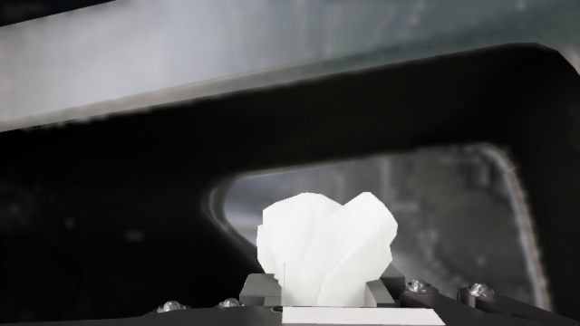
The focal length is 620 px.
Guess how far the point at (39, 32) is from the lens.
13.1 centimetres.
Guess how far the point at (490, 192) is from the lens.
22.4 centimetres.
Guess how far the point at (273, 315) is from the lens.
8.1 centimetres.
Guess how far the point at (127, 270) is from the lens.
20.2 centimetres.
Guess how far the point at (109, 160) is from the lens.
19.6 centimetres.
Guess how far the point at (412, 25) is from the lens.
12.1 centimetres.
